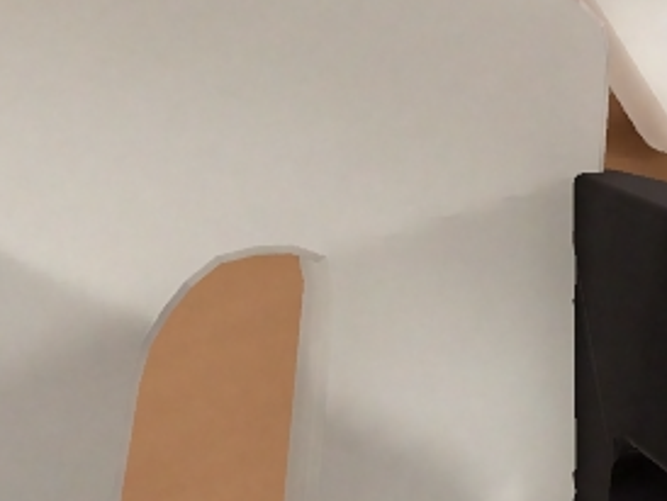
- Let me know the depth of point (488, 200). Reply in plain English.
- 0.077 m from the camera.
- How far from the camera would you say point (410, 251) is? Reply in plain English.
- The depth is 0.076 m.
- From where this photo was taken, how far away is point (502, 465)? Reply in plain English.
- I'd estimate 0.077 m.
- Please determine how far apart point (488, 200) and point (544, 288) are. Reply in plain English.
- approx 0.005 m
- Could you estimate how far point (585, 378) is from the camera? Reply in plain English.
- It's about 0.075 m away.
